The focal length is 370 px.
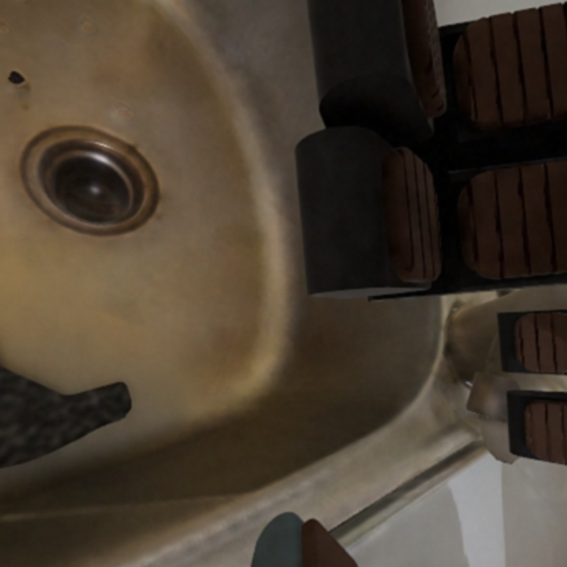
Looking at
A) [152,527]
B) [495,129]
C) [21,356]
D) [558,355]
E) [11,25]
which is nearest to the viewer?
[495,129]

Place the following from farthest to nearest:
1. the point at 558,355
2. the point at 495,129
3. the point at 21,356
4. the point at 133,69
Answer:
the point at 133,69 > the point at 21,356 > the point at 558,355 > the point at 495,129

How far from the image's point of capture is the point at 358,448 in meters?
0.175

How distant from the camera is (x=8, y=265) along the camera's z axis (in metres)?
0.301

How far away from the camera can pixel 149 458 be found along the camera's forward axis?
0.258 meters

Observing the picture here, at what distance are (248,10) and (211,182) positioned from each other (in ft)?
0.622

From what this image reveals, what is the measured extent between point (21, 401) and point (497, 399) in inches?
11.67

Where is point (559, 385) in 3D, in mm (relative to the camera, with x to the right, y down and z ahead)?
(131, 48, 168)

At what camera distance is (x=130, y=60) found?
0.421 metres

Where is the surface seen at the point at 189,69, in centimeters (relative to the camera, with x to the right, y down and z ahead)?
(-10.7, -24.5, 45.1)

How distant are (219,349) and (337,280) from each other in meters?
0.324

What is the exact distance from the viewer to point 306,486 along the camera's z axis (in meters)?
0.152

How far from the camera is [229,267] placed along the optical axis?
394 millimetres

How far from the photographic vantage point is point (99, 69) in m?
0.401

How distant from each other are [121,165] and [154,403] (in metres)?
0.245

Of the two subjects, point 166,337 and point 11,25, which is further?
point 11,25

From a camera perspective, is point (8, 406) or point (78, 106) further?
point (78, 106)

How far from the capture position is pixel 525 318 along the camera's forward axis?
111 millimetres

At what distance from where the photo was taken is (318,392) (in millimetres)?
279

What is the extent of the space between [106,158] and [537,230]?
0.416m

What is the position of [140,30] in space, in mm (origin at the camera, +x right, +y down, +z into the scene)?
(-156, -275, 434)

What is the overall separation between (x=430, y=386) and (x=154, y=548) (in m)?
0.162

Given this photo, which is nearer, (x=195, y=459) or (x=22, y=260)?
(x=195, y=459)
